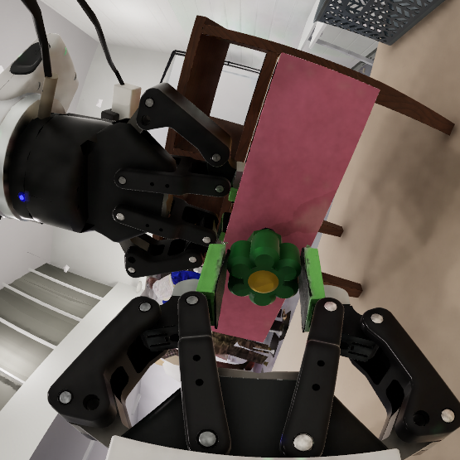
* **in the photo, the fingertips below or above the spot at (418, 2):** below
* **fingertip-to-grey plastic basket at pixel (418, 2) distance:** 0.43 m
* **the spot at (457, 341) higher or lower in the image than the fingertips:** lower
